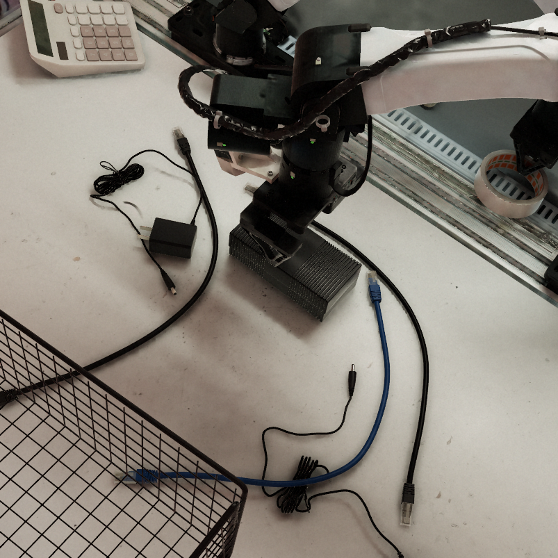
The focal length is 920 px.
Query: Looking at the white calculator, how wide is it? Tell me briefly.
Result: I'd put it at 14.8 centimetres.
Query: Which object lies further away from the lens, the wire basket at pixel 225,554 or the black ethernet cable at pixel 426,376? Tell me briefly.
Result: The black ethernet cable, it's more distant.
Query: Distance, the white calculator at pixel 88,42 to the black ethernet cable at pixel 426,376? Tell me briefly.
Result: About 61.9 centimetres, straight-line.
